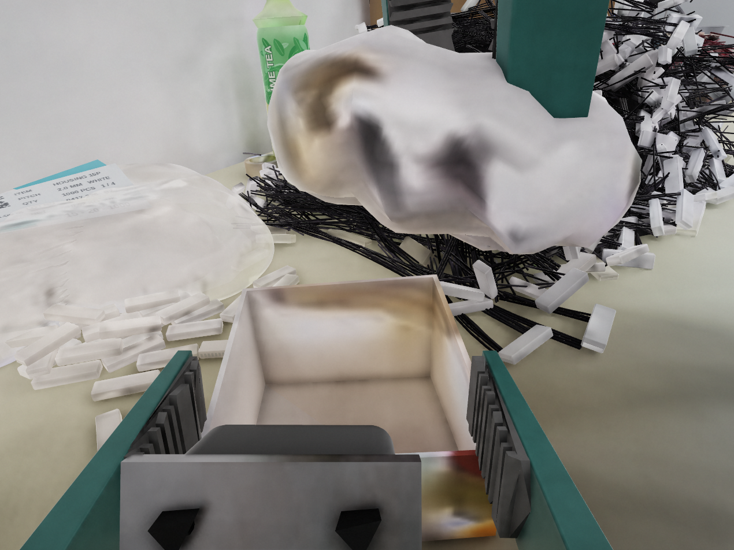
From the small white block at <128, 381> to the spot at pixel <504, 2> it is 9 in.
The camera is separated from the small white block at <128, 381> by 10 in.
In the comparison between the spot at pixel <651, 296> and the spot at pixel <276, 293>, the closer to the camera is the spot at pixel <276, 293>.
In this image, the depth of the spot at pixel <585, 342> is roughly 10 in.
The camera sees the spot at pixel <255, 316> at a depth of 9 in.
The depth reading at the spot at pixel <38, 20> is 17 in.
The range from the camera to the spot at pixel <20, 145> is 17 in.
